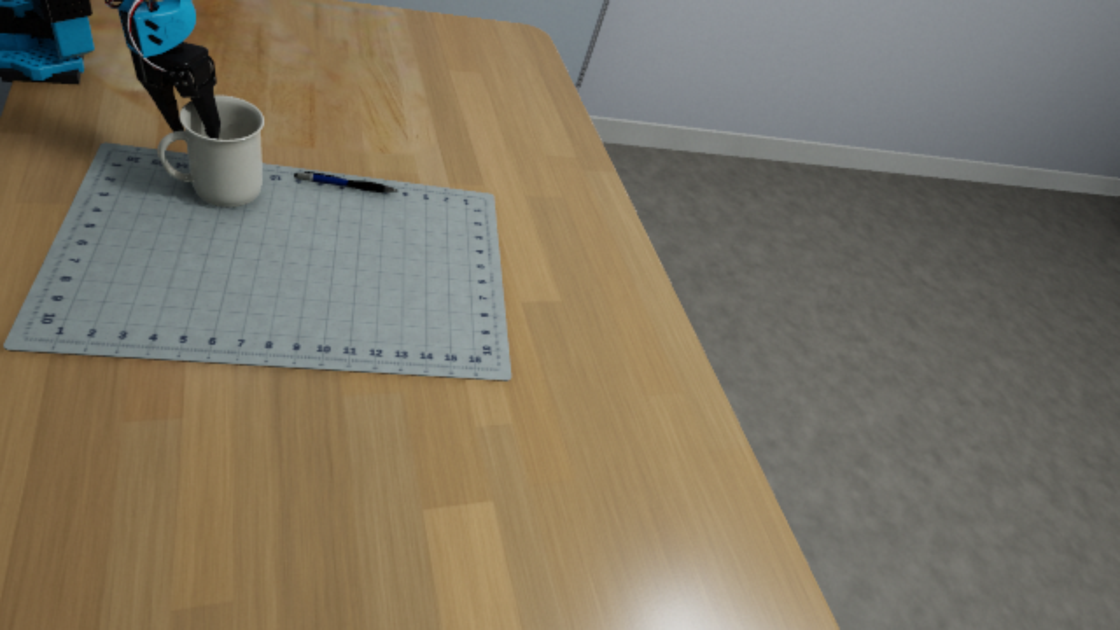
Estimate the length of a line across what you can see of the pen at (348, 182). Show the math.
Physical span ≈ 12.2 cm
Edge pixels: (294, 173), (397, 191)
Span in the image = √((397 - 294)² + (191 - 173)²) = 105 px
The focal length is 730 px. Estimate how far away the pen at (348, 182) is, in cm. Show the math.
Depth = focal length × physical span / span in the image = 730 × 12.2 / 105 = 84.8 cm
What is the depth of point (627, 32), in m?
2.237
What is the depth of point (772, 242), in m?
2.390
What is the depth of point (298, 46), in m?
1.074
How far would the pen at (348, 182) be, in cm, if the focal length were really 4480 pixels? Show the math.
Depth = focal length × physical span / span in the image = 4480 × 12.2 / 105 = 520.5 cm
